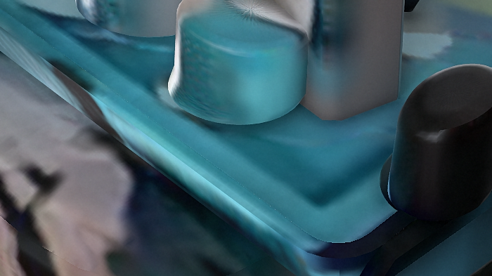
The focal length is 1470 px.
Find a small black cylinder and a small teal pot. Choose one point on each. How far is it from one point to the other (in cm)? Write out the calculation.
Small black cylinder: pixel (441, 135), depth ≈ 55.4 cm
Small teal pot: pixel (225, 34), depth ≈ 61.2 cm
Difference across the image ≈ 9.3 cm
Depth difference = 61.2 - 55.4 = 5.8 cm
Total distance = sqrt(difference across the image^2 + depth difference^2) = sqrt(9.3^2 + 5.8^2) = 11.0 cm
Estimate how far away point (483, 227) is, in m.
0.625
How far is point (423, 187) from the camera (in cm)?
57.3
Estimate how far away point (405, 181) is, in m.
0.577
